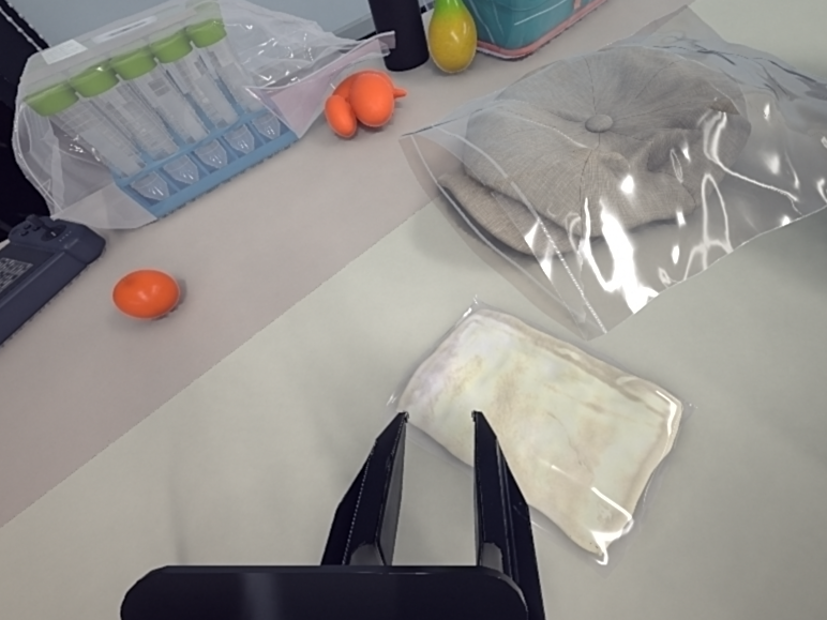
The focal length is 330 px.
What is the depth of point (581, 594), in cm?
15.2
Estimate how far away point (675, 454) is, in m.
0.175
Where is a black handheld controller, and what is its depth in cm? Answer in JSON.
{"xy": [55, 255], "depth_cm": 32.5}
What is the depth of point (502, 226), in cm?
24.3
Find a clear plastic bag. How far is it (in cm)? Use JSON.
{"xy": [693, 163], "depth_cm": 23.5}
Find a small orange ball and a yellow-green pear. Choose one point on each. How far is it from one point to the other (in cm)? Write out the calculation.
Small orange ball: at (129, 295), depth ≈ 26.5 cm
Yellow-green pear: at (449, 13), depth ≈ 40.7 cm
Gap across the image ≈ 44.6 cm
Depth gap = 40.7 - 26.5 = 14.2 cm
Distance = sqrt(gap across the image^2 + depth gap^2) = sqrt(44.6^2 + 14.2^2) = 46.8 cm
